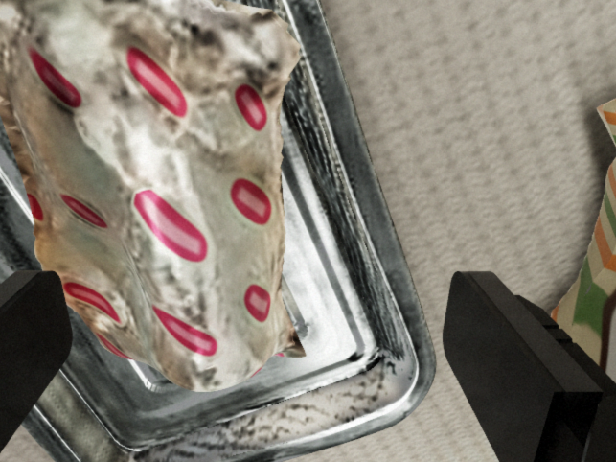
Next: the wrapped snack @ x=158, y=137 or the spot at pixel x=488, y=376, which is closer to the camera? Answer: From the camera's viewpoint, the closer of the wrapped snack @ x=158, y=137 and the spot at pixel x=488, y=376 is the spot at pixel x=488, y=376.
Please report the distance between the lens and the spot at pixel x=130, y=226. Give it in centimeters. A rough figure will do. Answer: In this image, the depth of the spot at pixel x=130, y=226 is roughly 13 cm.
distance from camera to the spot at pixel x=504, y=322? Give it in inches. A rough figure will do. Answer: In this image, the depth of the spot at pixel x=504, y=322 is roughly 3 in.
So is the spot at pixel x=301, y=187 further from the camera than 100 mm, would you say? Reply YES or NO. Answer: YES
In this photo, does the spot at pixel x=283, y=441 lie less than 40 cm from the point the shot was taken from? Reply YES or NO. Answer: YES
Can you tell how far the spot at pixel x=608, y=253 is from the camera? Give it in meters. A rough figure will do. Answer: The spot at pixel x=608, y=253 lies at roughly 0.19 m from the camera.
